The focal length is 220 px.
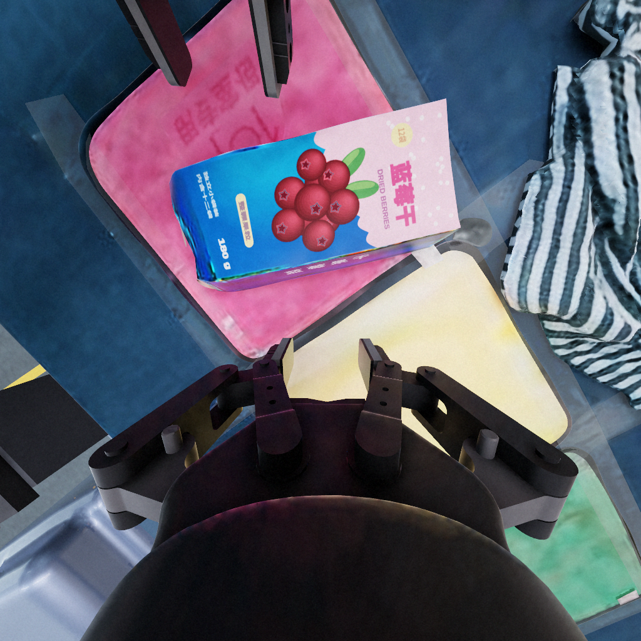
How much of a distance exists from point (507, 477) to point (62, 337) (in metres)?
0.410

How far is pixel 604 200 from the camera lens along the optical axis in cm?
20.2

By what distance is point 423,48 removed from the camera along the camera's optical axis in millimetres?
206

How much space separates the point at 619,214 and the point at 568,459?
0.913 feet

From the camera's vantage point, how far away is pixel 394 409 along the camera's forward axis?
0.073 meters

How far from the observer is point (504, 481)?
6.2cm

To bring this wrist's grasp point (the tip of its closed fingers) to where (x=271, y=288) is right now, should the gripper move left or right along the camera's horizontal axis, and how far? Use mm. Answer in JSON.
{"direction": "left", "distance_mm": 58}

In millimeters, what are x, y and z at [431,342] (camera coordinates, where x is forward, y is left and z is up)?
(250, -127, -25)

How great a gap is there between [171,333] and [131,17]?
236 millimetres

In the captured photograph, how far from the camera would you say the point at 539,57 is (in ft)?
0.676

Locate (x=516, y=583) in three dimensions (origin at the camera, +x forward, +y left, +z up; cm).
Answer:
(2.4, -2.2, -2.9)

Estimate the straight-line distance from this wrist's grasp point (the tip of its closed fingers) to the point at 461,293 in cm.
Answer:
18.2

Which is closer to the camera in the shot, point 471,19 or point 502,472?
point 502,472

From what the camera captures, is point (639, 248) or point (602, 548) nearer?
point (639, 248)

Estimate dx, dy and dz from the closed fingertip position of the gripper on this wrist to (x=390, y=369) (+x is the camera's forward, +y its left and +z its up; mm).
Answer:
(-47, -31, -1)

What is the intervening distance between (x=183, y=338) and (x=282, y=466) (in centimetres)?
25.4

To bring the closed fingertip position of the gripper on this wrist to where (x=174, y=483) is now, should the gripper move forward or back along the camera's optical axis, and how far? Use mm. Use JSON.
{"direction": "back", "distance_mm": 98}

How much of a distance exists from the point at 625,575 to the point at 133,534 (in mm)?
739

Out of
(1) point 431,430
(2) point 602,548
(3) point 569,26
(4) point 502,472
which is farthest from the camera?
(2) point 602,548

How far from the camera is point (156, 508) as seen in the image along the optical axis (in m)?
0.058

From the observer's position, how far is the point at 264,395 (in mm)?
80

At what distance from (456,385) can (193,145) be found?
0.989 ft

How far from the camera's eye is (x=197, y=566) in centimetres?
2.3

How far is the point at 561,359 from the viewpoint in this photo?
24.9cm

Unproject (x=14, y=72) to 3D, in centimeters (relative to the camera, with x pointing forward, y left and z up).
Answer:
(21.3, 30.0, 24.3)

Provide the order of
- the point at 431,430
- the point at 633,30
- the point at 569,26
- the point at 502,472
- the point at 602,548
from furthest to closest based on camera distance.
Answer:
the point at 602,548 → the point at 569,26 → the point at 633,30 → the point at 431,430 → the point at 502,472

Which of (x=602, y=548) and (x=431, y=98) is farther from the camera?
(x=602, y=548)
